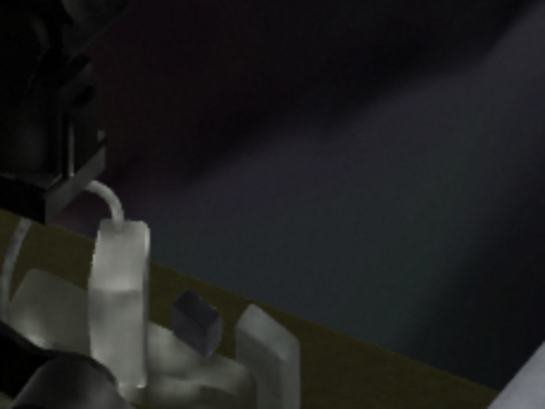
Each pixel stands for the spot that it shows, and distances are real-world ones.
[INFO] distance pixel (51, 103) to pixel (101, 279): 0.19 m.
[INFO] pixel (65, 386) depth (from camera): 2.36 m.
[INFO] distance camera to pixel (10, 355): 2.40 m.
[INFO] pixel (243, 400) z distance from camera: 3.12 m.
[INFO] estimated depth of pixel (74, 60): 2.94 m.
[INFO] pixel (51, 103) depth estimate: 2.93 m.
[INFO] pixel (101, 279) depth from viewpoint: 3.09 m.
